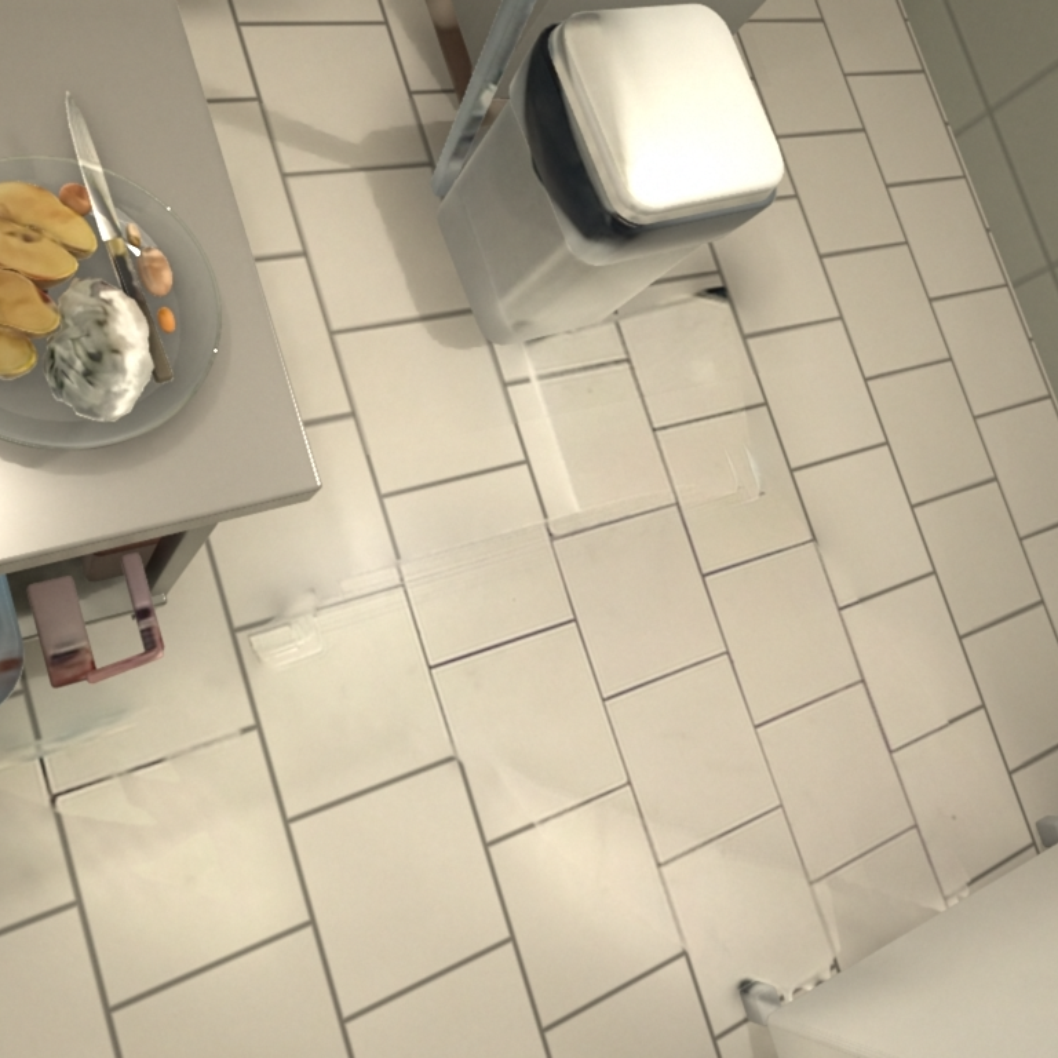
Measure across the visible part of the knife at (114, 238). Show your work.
Actual size ≈ 21.2 cm
Opposite edges: (66, 99), (164, 382)
Size in the image = √((164 − 66)² + (382 − 99)²) = 299 px
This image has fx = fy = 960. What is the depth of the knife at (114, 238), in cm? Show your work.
Distance from the camera = focal length × actual size ÷ size in the image = 960 × 21.2 ÷ 299 = 68.1 cm
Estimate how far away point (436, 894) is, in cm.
158.6
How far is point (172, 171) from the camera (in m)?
0.738
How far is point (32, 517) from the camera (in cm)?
64.4
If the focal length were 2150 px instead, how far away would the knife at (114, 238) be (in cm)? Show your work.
Distance from the camera = focal length × actual size ÷ size in the image = 2150 × 21.2 ÷ 299 = 152.4 cm
